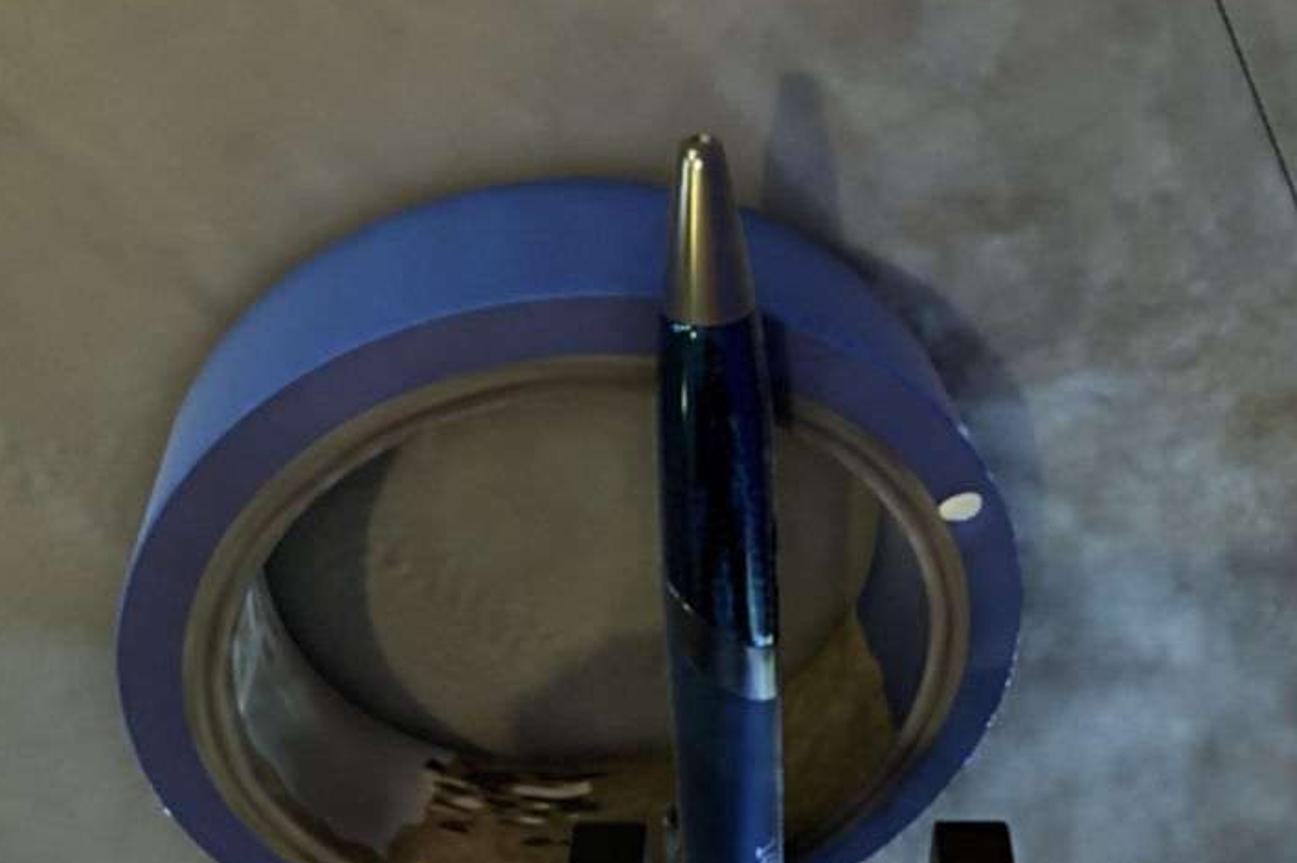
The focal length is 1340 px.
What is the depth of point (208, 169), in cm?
12.7
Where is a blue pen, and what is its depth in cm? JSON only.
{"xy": [726, 579], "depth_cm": 12.3}
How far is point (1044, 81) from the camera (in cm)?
13.7
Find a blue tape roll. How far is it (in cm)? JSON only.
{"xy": [528, 257], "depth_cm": 12.0}
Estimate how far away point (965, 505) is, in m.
0.137
